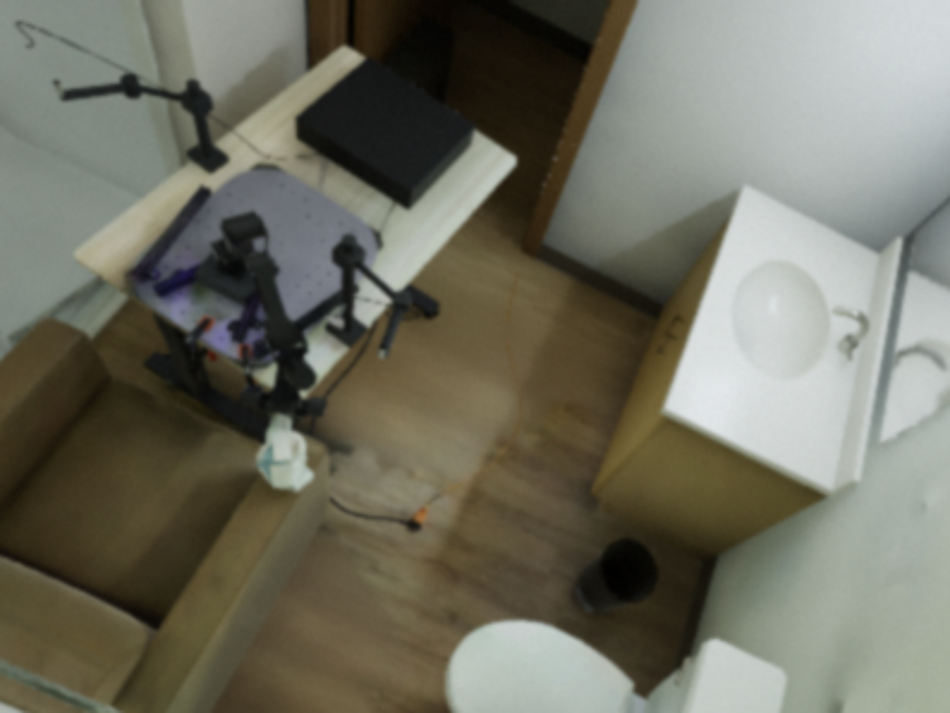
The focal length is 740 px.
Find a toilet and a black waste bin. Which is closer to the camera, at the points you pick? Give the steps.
Toilet: at (494, 695), depth ≈ 196.5 cm
Black waste bin: at (635, 577), depth ≈ 259.2 cm
Compare the depths: 196.5 < 259.2
Answer: toilet
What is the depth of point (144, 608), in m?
1.85
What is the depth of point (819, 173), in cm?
237.9
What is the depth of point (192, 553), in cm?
191.6
